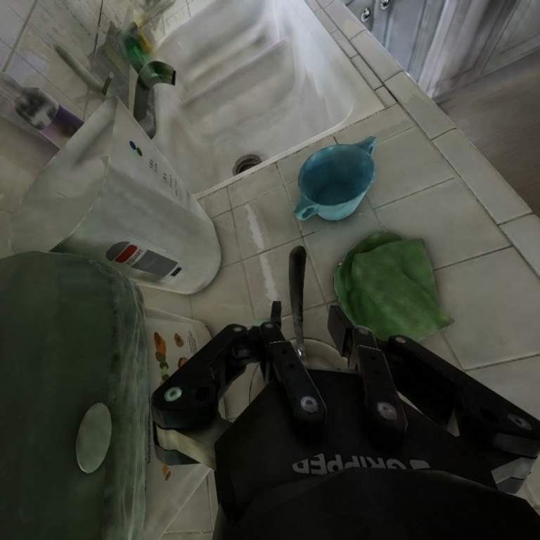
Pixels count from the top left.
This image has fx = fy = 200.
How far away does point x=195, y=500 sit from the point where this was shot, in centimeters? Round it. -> 26 centimeters
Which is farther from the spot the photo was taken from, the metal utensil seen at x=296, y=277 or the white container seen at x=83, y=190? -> the white container
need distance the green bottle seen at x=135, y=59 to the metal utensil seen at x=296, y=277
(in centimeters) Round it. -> 93 centimeters
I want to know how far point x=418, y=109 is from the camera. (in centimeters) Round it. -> 32 centimeters
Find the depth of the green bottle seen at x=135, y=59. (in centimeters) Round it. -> 65 centimeters
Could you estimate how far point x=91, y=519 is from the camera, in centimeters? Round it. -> 11 centimeters
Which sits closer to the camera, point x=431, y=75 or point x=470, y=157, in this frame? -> point x=470, y=157
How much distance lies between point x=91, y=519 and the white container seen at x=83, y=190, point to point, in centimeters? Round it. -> 31 centimeters
